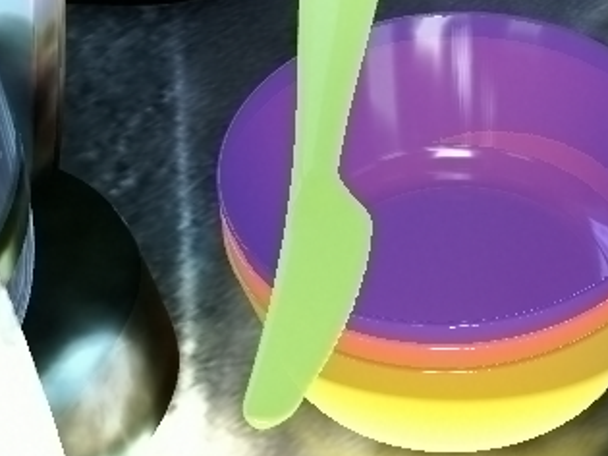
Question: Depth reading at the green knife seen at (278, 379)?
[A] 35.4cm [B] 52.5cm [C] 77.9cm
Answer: B

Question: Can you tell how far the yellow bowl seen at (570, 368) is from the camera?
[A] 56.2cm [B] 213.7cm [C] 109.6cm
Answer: A

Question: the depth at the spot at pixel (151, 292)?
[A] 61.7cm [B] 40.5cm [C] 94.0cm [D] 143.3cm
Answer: A

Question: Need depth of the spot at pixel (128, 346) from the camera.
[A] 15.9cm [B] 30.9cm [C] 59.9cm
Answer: C

